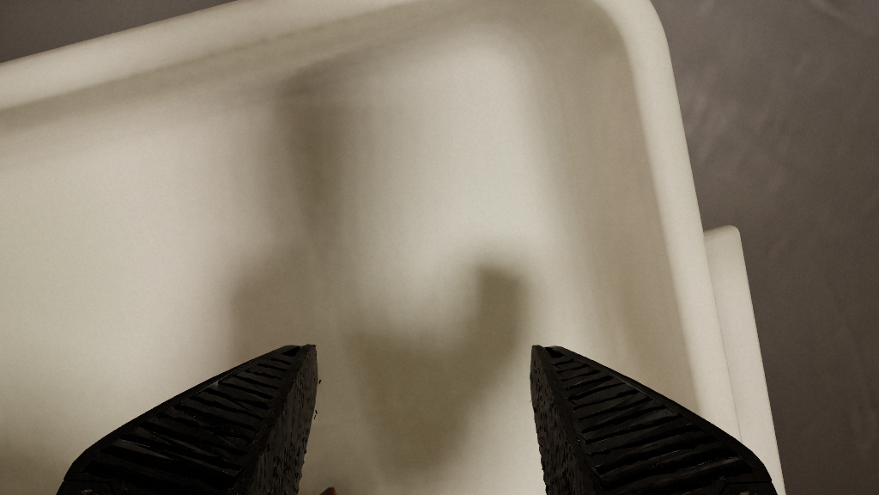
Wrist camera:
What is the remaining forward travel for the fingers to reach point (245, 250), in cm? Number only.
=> 10.2
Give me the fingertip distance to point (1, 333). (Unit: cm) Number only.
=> 17.3
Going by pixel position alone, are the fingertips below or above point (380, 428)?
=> above
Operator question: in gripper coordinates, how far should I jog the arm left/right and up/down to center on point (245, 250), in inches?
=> 2.3 left, 1.1 down
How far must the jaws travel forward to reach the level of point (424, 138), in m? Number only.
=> 0.114
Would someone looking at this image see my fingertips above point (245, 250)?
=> no
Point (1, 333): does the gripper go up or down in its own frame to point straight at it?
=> down
